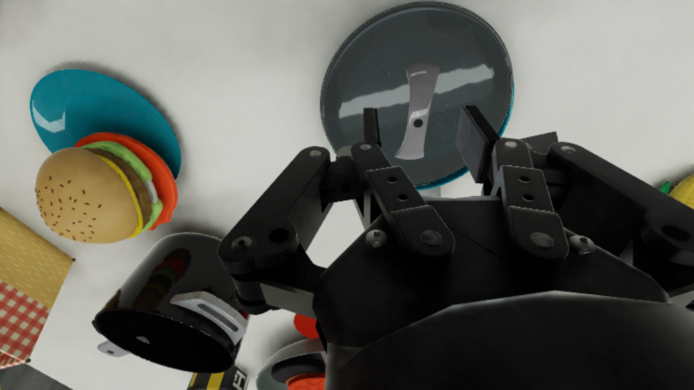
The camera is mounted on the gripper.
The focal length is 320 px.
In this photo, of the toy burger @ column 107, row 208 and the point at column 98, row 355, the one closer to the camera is the toy burger @ column 107, row 208.
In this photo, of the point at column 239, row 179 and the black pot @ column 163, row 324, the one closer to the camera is the point at column 239, row 179.
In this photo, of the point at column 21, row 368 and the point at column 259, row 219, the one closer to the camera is the point at column 259, row 219.
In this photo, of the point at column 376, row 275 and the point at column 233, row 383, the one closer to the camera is the point at column 376, row 275.
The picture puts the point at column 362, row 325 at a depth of 6.7 centimeters.
